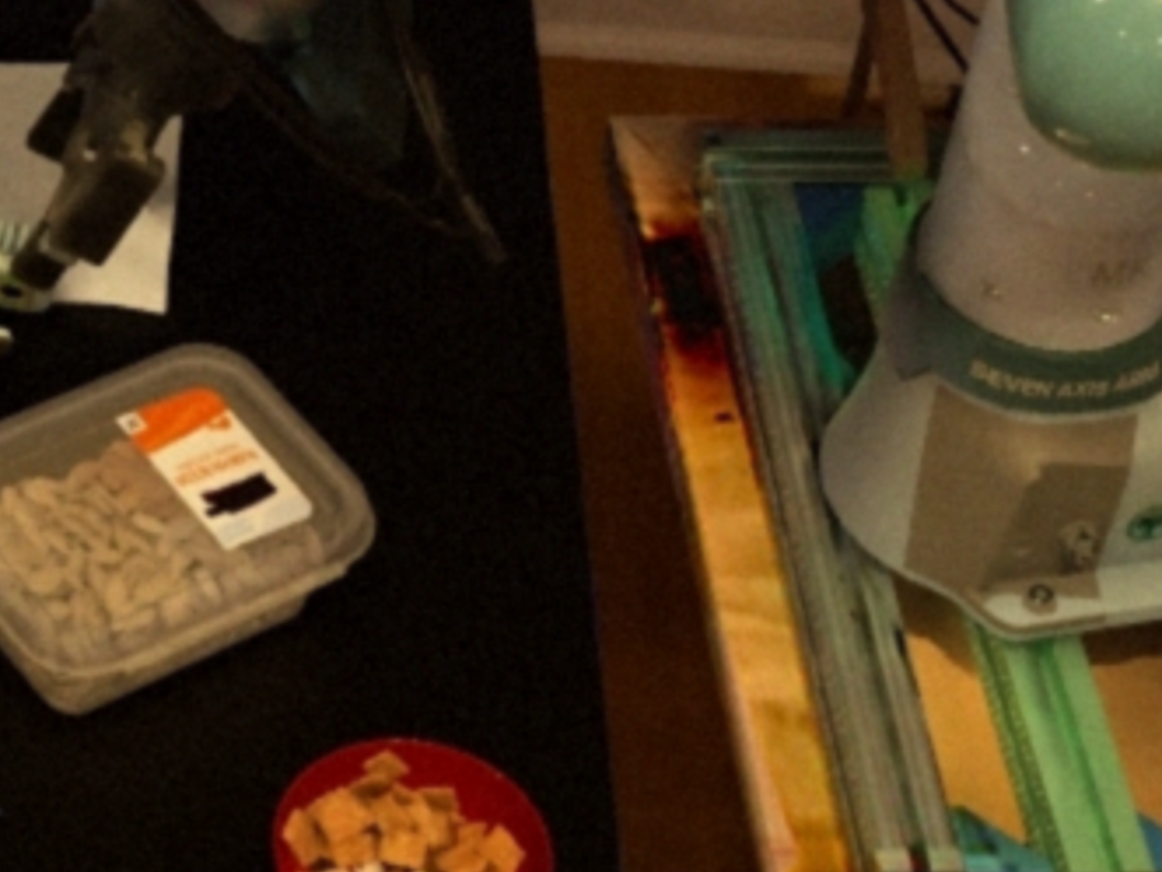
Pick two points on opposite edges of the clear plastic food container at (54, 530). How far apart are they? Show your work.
True size ≈ 13.4 cm
Edges: (83, 385), (207, 654)
Size in the image = √((207 − 83)² + (654 − 385)²) = 296 px
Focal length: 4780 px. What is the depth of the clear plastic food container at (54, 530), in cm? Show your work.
Depth = focal length × true size / size in the image = 4780 × 13.4 / 296 = 216.4 cm
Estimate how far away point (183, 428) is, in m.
2.150
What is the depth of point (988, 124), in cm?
198.2
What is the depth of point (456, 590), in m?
2.195
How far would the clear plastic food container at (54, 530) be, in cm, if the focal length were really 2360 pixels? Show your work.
Depth = focal length × true size / size in the image = 2360 × 13.4 / 296 = 106.8 cm
